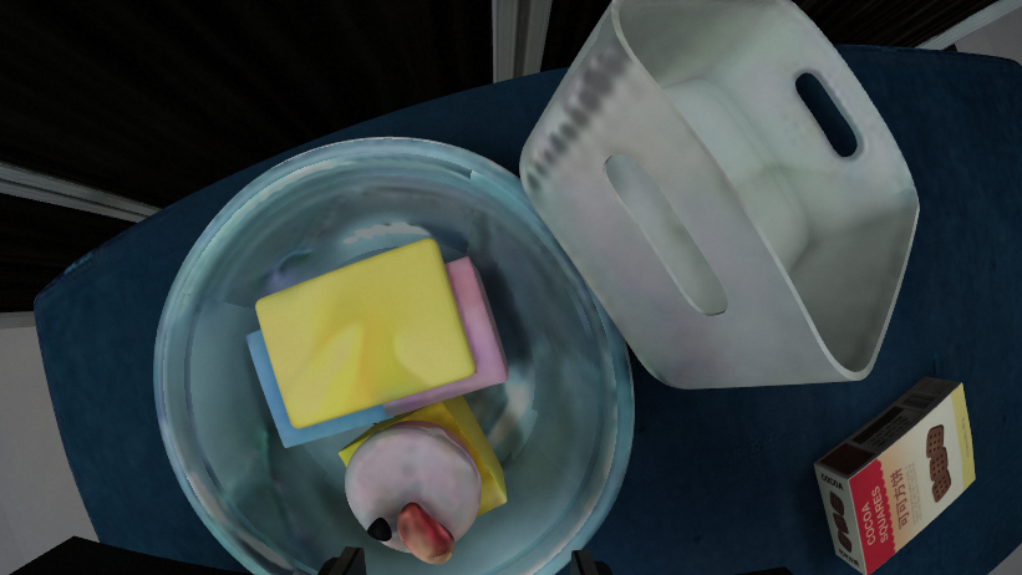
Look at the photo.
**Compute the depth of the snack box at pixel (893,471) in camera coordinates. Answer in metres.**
Somewhere near 0.29 m.

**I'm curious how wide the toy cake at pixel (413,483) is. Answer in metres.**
Maybe 0.07 m.

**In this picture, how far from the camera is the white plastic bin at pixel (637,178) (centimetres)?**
I'd say 25 cm.

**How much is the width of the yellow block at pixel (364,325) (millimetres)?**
Something like 73 mm.

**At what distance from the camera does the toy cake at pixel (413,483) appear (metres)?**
Roughly 0.23 m from the viewpoint.

